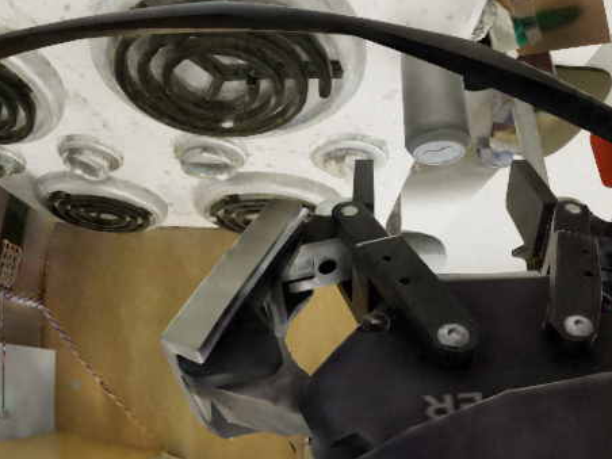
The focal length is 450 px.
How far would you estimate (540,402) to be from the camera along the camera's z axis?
0.041m

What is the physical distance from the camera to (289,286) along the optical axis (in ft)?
0.425

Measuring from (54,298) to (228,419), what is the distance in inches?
17.94

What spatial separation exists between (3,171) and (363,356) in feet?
1.109

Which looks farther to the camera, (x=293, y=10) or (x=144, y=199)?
(x=144, y=199)

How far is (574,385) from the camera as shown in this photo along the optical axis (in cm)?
4.2

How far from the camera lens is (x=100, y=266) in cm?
46.3

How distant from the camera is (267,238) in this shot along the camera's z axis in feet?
0.359

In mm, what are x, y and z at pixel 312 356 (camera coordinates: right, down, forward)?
(4, 125, 430)

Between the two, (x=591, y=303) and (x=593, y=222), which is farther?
(x=593, y=222)

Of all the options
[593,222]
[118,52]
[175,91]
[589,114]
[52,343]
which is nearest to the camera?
[589,114]

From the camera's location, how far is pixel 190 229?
18.59 inches

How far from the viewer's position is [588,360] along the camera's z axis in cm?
7.1

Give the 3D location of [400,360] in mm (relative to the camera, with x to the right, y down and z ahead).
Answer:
(17, 25, 80)

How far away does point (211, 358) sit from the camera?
86mm

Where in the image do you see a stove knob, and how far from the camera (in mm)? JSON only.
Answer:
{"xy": [197, 161], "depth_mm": 290}

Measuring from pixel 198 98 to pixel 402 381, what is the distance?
0.182 m

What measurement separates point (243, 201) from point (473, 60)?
31.2 centimetres
